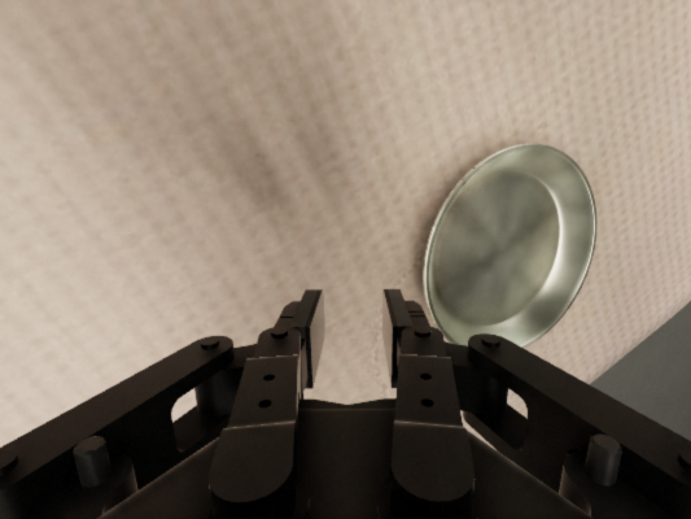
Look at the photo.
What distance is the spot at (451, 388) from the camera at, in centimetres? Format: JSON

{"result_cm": 7.8}

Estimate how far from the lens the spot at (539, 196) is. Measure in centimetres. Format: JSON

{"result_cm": 26.0}

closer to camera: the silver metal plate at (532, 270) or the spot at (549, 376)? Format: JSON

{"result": "spot at (549, 376)"}

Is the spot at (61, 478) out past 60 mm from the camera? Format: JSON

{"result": true}

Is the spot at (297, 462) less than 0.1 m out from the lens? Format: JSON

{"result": true}

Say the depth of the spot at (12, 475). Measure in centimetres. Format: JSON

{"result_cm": 6.7}

